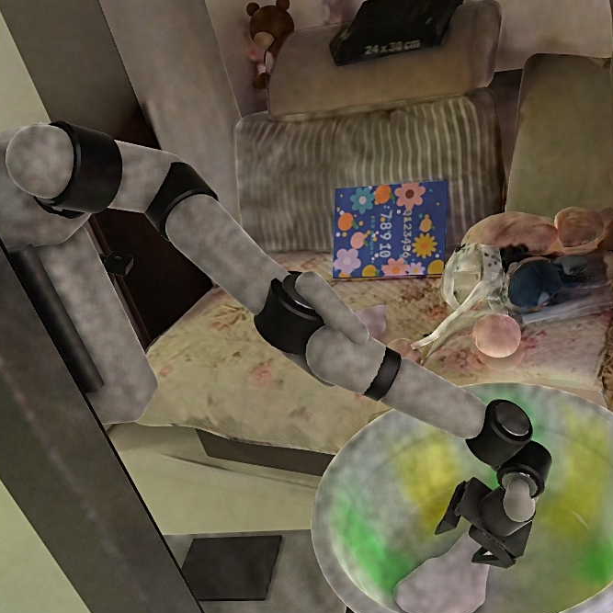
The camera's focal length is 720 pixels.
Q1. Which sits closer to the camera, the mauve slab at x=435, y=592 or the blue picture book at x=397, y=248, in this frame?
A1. The mauve slab is nearer.

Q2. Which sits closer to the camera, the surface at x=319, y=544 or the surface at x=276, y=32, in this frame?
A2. The surface at x=319, y=544 is nearer.

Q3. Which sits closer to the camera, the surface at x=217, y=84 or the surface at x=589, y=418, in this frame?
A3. The surface at x=589, y=418 is nearer.

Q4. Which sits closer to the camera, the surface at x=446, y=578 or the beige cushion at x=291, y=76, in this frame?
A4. The surface at x=446, y=578 is nearer.

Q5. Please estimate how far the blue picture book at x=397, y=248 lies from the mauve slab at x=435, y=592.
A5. Just about 0.9 m.

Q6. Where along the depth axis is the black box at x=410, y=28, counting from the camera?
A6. Roughly 1.8 m.

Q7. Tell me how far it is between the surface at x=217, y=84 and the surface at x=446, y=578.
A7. Close to 1.6 m.

